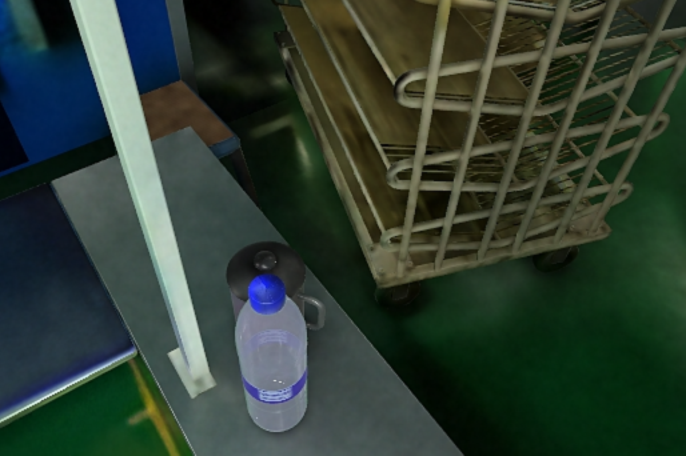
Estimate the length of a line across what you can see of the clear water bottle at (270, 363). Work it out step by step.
Actual size ≈ 6.4 cm
Edges: (238, 363), (306, 363)
Apparent size = 306 − 238 = 68 px
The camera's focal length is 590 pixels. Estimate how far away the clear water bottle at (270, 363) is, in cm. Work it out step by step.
Depth = focal length × actual size ÷ apparent size = 590 × 6.4 ÷ 68 = 55.5 cm
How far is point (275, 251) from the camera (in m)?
0.674
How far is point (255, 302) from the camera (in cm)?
48.1
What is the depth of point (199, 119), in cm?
137.9
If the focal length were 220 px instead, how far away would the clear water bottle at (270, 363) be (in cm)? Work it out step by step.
Depth = focal length × actual size ÷ apparent size = 220 × 6.4 ÷ 68 = 20.7 cm
